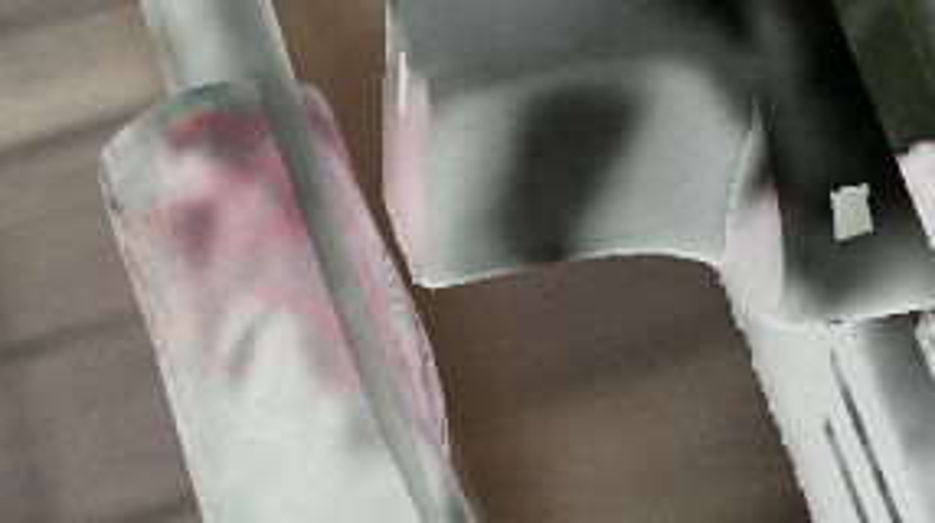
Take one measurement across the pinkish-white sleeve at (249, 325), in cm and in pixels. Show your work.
Real size ≈ 1.9 cm
Opposite edges: (157, 360), (329, 296)
Size in the image = sqrt((329 - 157)^2 + (360 - 296)^2) = 184 px
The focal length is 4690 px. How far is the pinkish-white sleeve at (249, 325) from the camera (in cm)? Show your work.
Distance = focal length * real size / size in the image = 4690 * 1.9 / 184 = 48.4 cm
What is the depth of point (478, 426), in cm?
98.4
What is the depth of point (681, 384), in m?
0.608
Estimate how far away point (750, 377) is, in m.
0.540
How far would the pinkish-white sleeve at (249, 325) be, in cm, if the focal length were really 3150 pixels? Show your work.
Distance = focal length * real size / size in the image = 3150 * 1.9 / 184 = 32.5 cm
